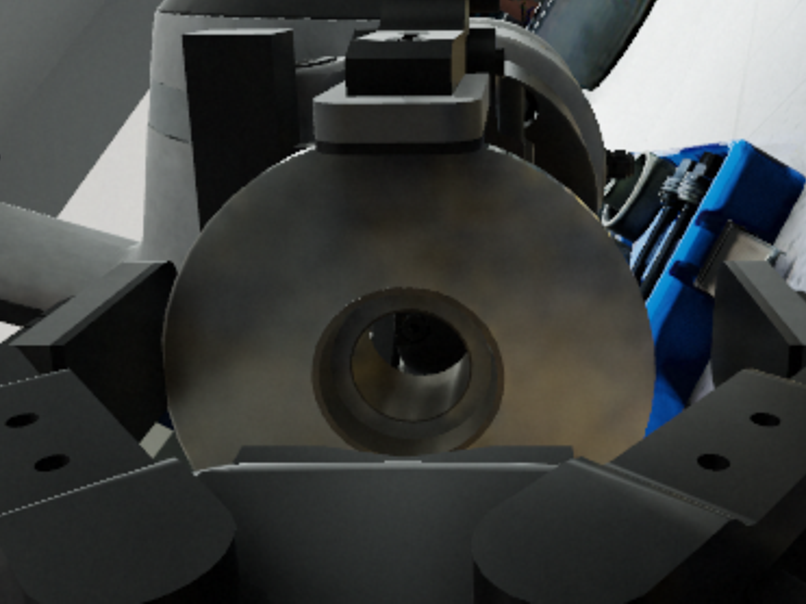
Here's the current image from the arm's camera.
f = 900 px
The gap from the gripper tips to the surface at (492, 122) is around 3.6 centimeters.
